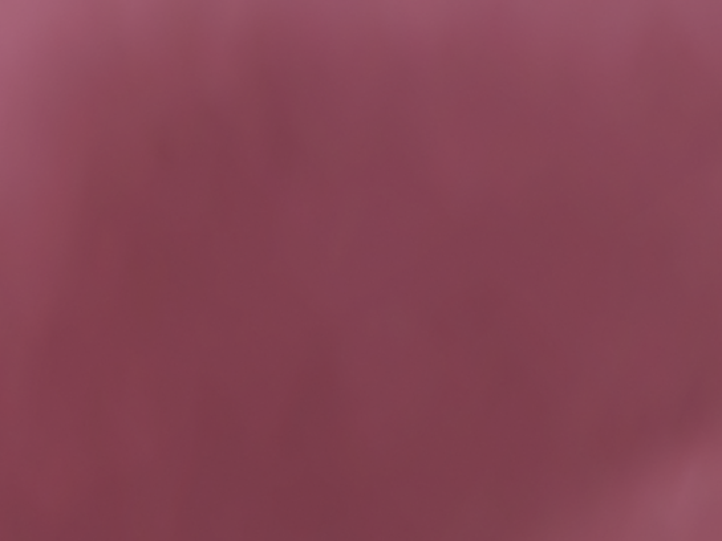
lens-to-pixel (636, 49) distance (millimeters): 63
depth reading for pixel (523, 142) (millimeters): 65
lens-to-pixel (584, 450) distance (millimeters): 65
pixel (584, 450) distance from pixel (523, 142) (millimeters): 17
